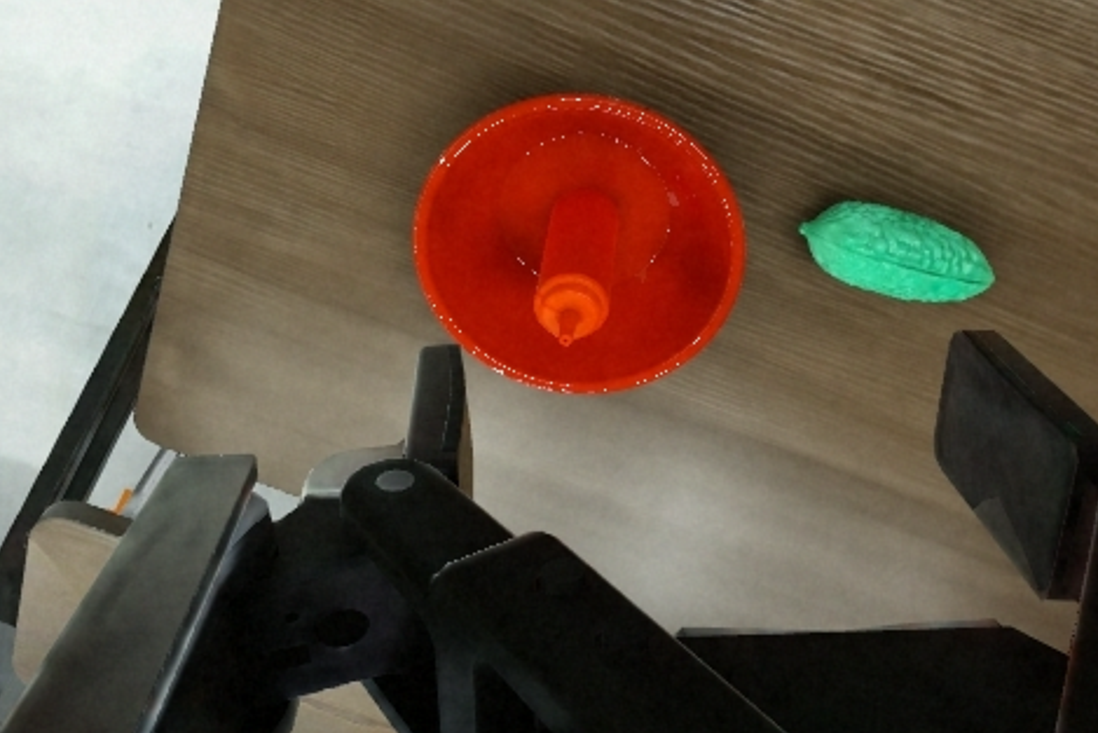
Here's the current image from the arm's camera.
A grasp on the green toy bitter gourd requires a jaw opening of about 0.040 metres.
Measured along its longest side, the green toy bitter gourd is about 0.097 metres.
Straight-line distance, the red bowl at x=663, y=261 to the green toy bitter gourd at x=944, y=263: 0.136 metres.
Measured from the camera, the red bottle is 0.490 metres away.
